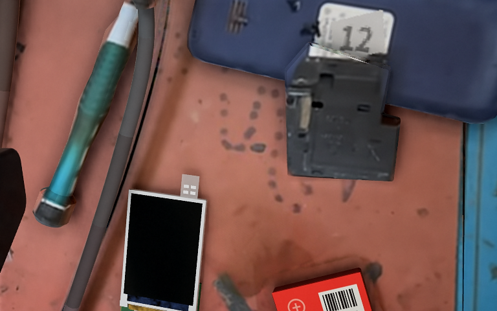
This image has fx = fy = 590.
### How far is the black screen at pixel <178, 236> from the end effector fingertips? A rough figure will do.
about 14 cm

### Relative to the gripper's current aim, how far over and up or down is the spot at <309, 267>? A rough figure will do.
right: 2 cm, down: 8 cm

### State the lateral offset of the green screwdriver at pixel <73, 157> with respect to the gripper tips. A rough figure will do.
left: 7 cm

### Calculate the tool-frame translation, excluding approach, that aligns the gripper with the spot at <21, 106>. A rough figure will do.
left: 10 cm, down: 3 cm

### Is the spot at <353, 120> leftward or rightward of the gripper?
right

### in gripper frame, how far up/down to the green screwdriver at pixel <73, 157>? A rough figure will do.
down: 4 cm

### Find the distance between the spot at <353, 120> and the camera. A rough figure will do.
about 21 cm

